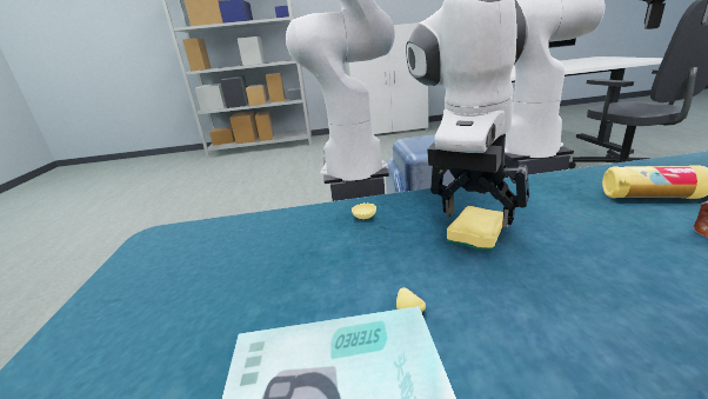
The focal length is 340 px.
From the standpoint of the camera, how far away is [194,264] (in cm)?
58.7

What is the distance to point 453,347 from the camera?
15.00 inches

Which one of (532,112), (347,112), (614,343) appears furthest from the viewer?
(532,112)

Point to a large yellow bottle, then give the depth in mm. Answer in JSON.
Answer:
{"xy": [635, 180], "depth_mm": 618}

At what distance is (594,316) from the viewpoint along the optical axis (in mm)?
402

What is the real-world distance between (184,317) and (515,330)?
0.430m

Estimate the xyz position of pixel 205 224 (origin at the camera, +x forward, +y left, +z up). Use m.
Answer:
(0.724, 0.318, -0.052)

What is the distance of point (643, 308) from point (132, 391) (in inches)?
23.41

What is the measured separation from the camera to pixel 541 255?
0.516 m

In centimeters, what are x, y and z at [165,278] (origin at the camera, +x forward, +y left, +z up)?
(55.7, 31.0, -12.9)

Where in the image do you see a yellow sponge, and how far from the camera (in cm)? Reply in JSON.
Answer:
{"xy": [476, 224], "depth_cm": 56.7}

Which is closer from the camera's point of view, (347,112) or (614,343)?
(614,343)

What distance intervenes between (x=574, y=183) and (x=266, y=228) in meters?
0.666

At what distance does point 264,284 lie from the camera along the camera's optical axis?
1.699 ft

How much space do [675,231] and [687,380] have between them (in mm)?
319

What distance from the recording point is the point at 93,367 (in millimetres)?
404

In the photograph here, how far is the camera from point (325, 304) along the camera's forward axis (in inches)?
18.31

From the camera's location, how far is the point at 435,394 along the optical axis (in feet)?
0.766

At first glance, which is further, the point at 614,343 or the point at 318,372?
the point at 614,343
